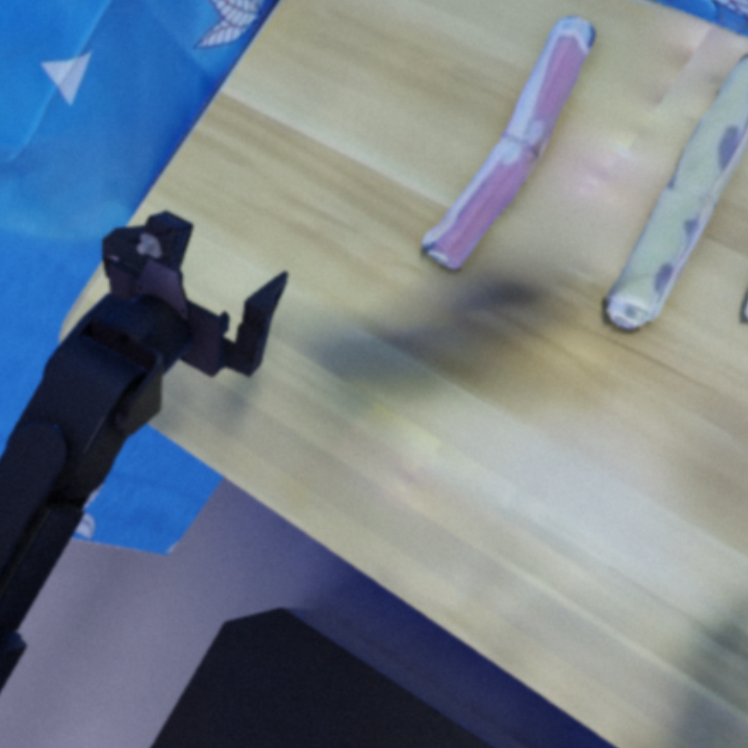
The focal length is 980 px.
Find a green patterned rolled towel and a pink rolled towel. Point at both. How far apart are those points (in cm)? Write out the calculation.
Green patterned rolled towel: at (637, 292), depth ~ 82.7 cm
Pink rolled towel: at (571, 31), depth ~ 90.2 cm
Offset across the image ~ 24.8 cm
Depth offset = 90.2 - 82.7 = 7.5 cm
Straight-line distance = sqrt(offset across the image**2 + depth offset**2) = sqrt(24.8**2 + 7.5**2) = 25.9 cm
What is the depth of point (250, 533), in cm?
168.1
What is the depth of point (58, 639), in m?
1.735
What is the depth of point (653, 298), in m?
0.829
